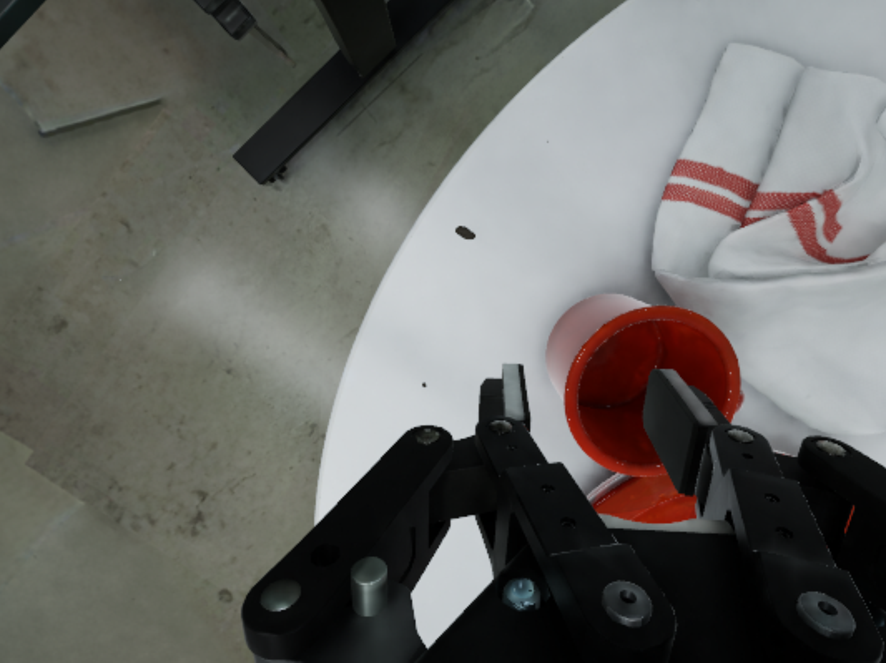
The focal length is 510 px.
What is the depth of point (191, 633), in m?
1.205
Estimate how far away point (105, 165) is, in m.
0.958
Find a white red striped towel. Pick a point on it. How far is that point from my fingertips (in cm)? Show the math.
Where the fingertips would meet: pixel (582, 390), depth ≈ 16.8 cm
White red striped towel: pixel (798, 218), depth ≈ 29.6 cm
Ahead = object depth − fingertip depth = 29.6 − 16.8 = 12.8 cm
Right of the fingertips ≈ 15.3 cm
Down from the fingertips ≈ -8.5 cm
Total distance = √(ahead² + right² + down²) = √(12.8² + 15.3² + (-8.5)²) = 21.7 cm
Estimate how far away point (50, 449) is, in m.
1.076
